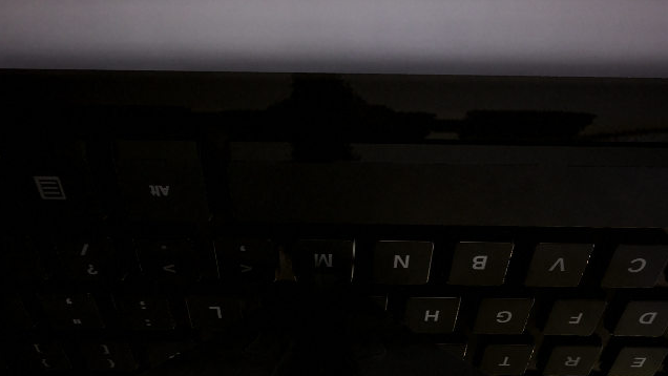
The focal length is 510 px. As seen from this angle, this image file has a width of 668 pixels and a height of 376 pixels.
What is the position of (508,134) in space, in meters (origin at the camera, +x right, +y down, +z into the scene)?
(0.037, -0.011, 0.106)

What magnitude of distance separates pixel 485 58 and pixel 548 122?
0.019 m

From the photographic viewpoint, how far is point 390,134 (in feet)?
0.348

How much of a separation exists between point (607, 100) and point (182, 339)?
12.1 cm

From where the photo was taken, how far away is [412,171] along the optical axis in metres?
0.108

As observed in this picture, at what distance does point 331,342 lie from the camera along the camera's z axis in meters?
0.093

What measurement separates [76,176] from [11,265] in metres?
0.035

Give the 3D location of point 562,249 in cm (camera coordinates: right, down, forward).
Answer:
(5.4, 1.5, 12.0)

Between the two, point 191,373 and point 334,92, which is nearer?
point 191,373

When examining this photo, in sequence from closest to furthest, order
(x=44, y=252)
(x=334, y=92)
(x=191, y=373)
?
1. (x=191, y=373)
2. (x=334, y=92)
3. (x=44, y=252)

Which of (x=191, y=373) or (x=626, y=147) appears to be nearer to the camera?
(x=191, y=373)

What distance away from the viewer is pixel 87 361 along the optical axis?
0.146m

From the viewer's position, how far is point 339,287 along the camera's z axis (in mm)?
108

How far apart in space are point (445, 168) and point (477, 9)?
32 mm

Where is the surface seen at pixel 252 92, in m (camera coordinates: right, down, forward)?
(-0.016, -0.019, 0.102)

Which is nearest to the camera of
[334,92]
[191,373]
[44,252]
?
[191,373]

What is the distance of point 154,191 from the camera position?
0.364ft

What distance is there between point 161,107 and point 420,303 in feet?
0.258

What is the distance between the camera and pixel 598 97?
10.2 cm

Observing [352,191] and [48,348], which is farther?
[48,348]

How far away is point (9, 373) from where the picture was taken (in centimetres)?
15.2

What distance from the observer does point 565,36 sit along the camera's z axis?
0.338ft

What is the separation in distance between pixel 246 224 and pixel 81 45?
5.2 cm
